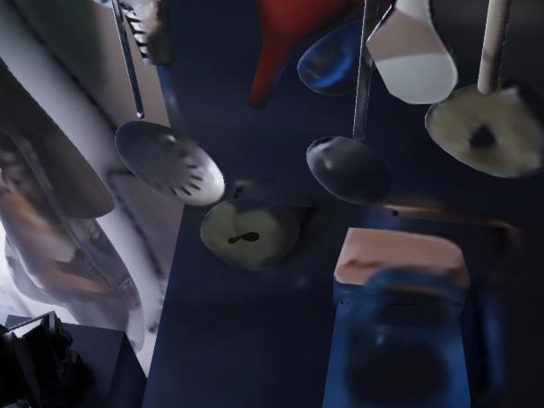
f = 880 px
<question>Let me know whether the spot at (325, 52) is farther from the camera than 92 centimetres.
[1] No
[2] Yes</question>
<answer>1</answer>
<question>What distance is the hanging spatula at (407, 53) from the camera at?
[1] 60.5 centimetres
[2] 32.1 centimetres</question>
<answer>1</answer>
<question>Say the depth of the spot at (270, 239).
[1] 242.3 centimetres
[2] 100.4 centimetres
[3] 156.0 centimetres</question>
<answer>2</answer>
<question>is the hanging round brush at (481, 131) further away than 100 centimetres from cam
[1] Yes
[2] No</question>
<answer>2</answer>
